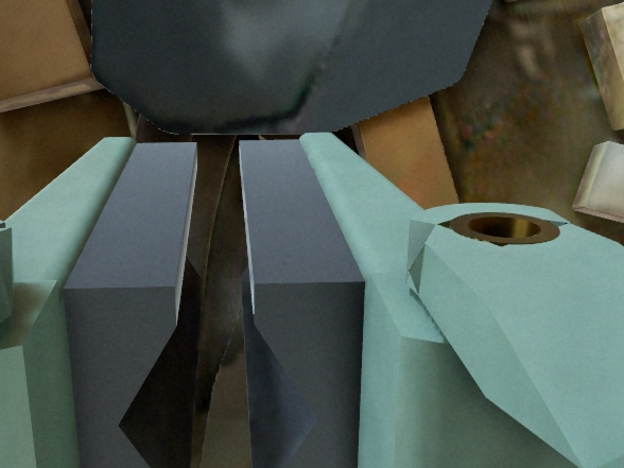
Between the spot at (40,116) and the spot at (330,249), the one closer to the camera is the spot at (330,249).
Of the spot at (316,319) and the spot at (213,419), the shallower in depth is the spot at (316,319).
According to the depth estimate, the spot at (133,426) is 5.8 cm from the camera.
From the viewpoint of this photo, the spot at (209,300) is 20.1 cm away.
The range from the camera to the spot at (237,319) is 19.3 cm.
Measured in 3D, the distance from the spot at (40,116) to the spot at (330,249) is 15.8 cm.
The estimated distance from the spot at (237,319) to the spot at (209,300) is 1.2 cm.
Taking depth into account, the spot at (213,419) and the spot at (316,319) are 14.5 cm apart.
